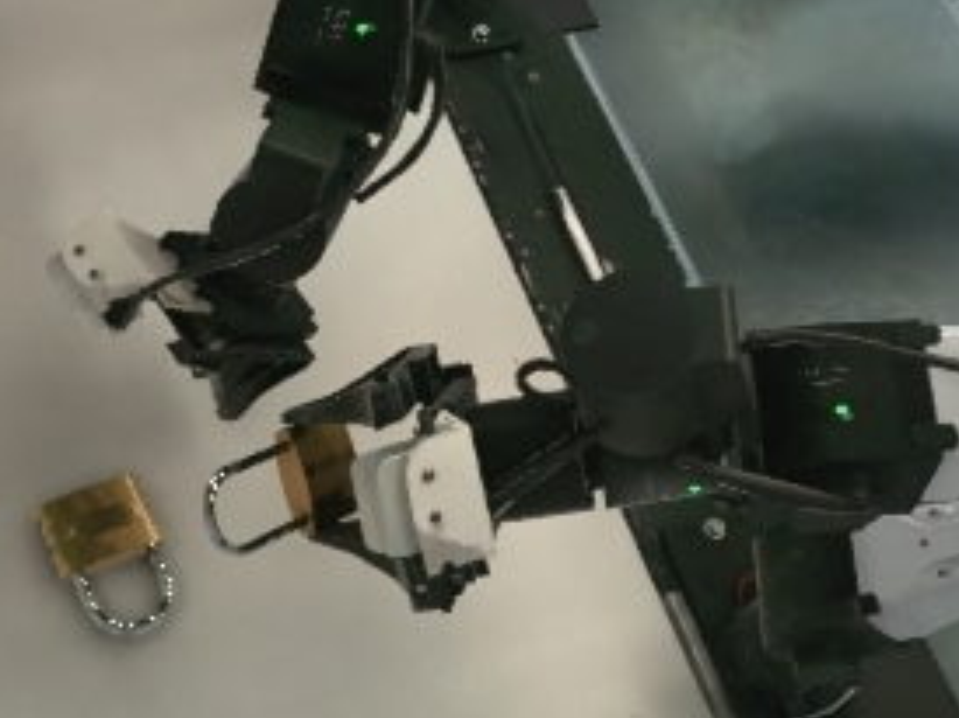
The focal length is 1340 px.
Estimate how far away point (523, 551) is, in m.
0.88
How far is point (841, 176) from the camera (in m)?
1.06
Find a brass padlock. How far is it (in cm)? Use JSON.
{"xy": [78, 527], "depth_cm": 82.5}
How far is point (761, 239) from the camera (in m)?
1.02
